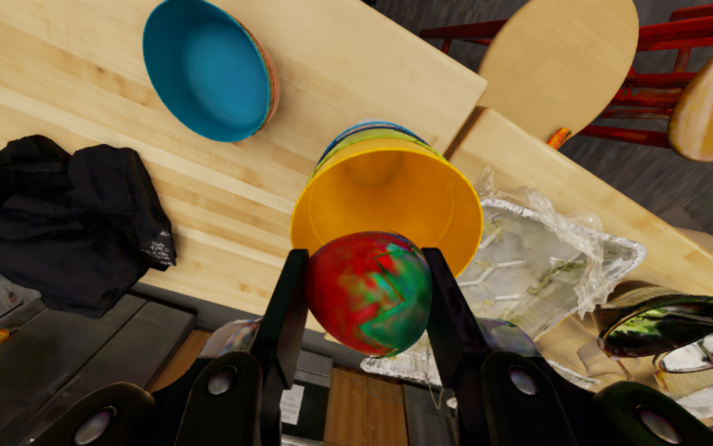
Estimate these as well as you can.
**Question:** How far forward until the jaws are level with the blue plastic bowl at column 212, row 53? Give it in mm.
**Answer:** 237 mm

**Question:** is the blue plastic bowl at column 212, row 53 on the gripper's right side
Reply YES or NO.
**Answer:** NO

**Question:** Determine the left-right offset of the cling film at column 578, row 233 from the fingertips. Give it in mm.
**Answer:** right by 294 mm

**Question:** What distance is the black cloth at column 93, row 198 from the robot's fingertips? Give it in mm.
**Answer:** 433 mm

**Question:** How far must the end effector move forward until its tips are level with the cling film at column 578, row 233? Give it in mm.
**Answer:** 171 mm

